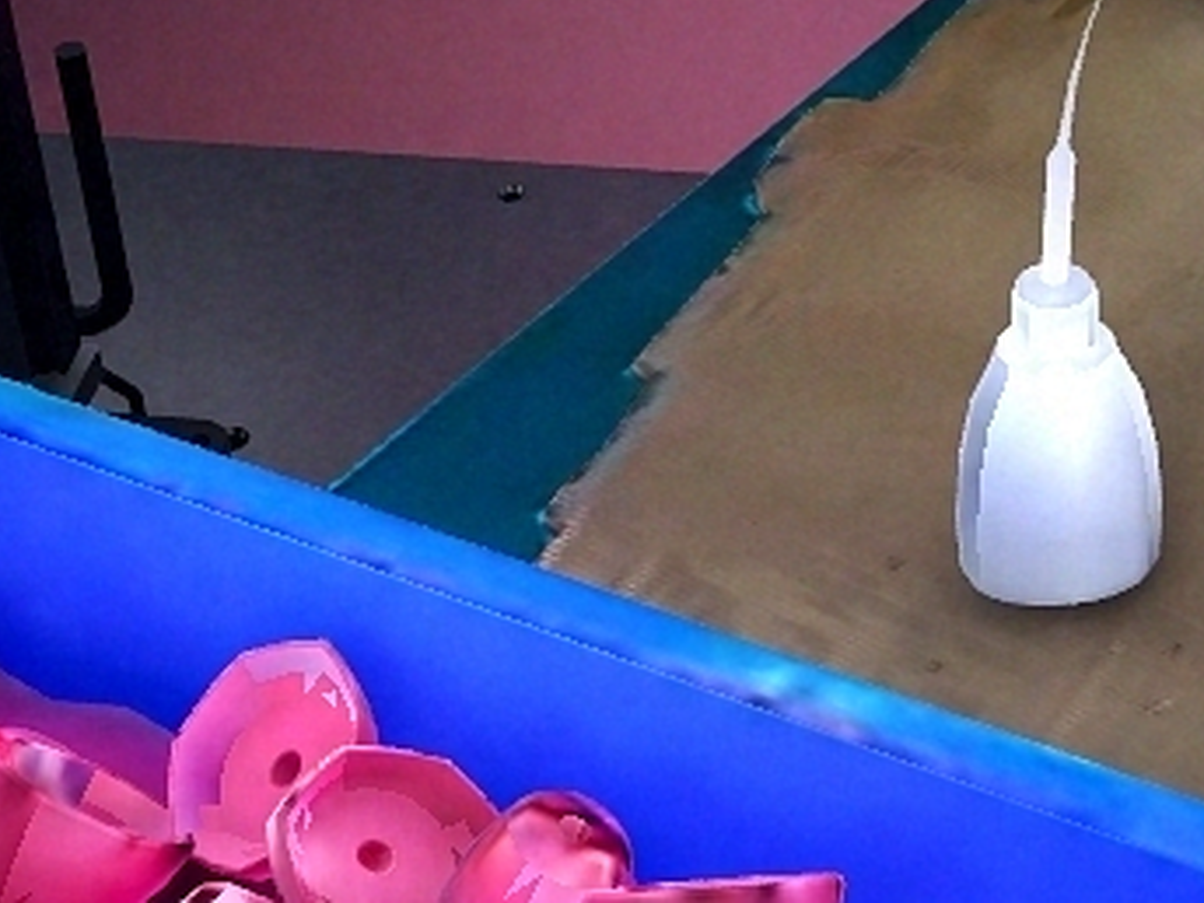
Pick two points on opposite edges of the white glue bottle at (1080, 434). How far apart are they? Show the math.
True size ≈ 3.3 cm
Edges: (963, 434), (1154, 434)
Apparent size = 1154 - 963 = 191 px
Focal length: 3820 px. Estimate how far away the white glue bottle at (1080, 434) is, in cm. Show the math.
Depth = focal length × true size / apparent size = 3820 × 3.3 / 191 = 66.0 cm
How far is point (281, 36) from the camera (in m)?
2.186
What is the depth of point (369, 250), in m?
1.317
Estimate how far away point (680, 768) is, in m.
0.576
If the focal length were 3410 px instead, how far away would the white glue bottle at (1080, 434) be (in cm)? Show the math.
Depth = focal length × true size / apparent size = 3410 × 3.3 / 191 = 58.9 cm
